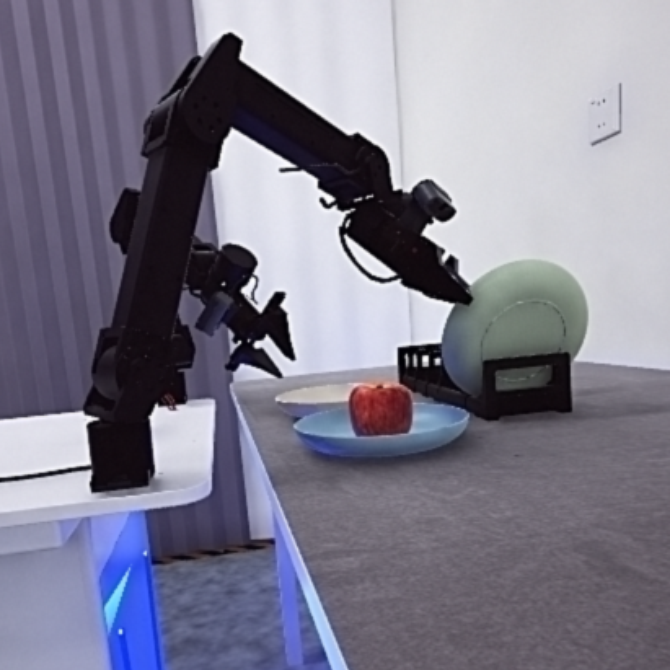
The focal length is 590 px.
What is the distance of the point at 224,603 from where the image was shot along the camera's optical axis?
1818 mm

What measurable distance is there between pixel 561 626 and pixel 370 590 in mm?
98

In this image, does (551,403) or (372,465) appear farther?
(551,403)

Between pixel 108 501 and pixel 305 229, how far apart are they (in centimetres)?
186.4

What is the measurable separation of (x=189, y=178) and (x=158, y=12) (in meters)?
1.878

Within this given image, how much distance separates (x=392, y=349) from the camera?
237.8 centimetres

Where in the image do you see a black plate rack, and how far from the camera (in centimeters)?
[537,400], 75.7 centimeters

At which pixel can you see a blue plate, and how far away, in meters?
(442, 419), 0.712 meters

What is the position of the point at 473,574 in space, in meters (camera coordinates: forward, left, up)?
(0.324, -0.079, -0.137)

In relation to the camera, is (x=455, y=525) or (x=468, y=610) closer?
(x=468, y=610)

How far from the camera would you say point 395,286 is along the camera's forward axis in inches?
93.77

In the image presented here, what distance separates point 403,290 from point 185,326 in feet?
4.510

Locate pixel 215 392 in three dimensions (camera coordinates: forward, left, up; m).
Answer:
(2.215, 0.460, -0.227)

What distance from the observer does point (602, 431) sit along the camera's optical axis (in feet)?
2.137

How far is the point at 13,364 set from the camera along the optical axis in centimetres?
204.4

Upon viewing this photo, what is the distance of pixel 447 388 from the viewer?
901 mm

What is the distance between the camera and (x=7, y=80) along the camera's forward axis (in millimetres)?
2040

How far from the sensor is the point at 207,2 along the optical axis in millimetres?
2216

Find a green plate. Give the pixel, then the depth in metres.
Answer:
(515,308), 0.742 metres
